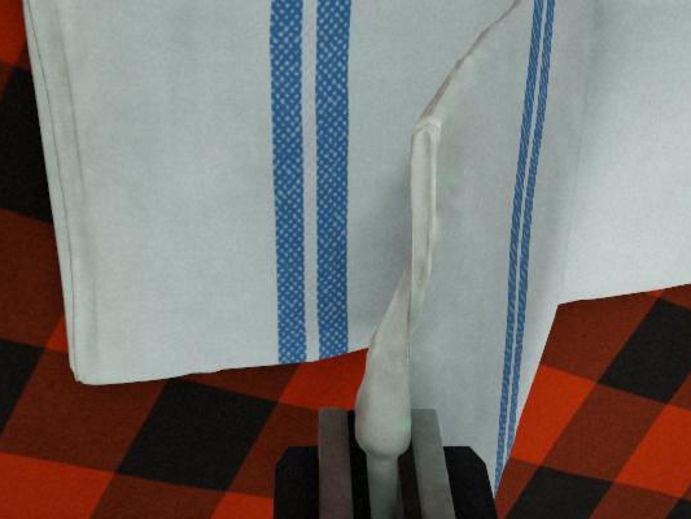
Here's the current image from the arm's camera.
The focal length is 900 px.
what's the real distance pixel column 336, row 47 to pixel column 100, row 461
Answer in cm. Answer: Roughly 15.7 cm.
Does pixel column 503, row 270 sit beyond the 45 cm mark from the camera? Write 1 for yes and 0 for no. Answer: 0
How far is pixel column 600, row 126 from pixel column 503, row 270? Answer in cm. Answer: Roughly 11.1 cm.
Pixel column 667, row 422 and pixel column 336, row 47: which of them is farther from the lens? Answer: Pixel column 667, row 422.
